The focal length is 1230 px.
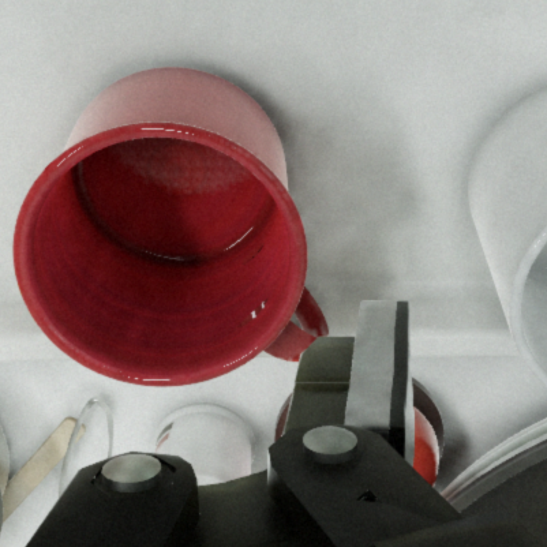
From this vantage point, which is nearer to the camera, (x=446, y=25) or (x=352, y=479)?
(x=352, y=479)

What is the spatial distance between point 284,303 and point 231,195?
0.080 m

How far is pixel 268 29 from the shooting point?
43.6 cm

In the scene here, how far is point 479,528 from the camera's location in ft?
0.316

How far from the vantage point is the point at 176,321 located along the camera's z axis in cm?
43.6

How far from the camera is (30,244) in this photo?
15.27 inches

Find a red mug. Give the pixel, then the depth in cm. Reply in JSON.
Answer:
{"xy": [212, 262], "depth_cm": 47.2}

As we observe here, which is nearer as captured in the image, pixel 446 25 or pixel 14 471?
pixel 446 25

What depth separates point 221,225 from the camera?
1.537 feet

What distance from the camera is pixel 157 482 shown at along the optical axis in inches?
4.51

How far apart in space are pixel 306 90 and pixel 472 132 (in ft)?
0.208

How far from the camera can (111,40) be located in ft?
1.438

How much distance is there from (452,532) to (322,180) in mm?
370

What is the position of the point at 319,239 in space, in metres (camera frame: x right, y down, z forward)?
(0.018, -0.013, 0.473)

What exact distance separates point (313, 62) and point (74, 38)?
0.084 m

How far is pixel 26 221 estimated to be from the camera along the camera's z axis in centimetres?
38.1

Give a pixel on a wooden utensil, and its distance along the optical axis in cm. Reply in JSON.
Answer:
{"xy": [23, 484], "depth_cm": 52.7}

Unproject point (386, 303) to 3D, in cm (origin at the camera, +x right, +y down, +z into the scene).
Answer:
(1.4, 0.4, 15.5)

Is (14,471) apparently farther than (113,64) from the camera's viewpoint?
Yes
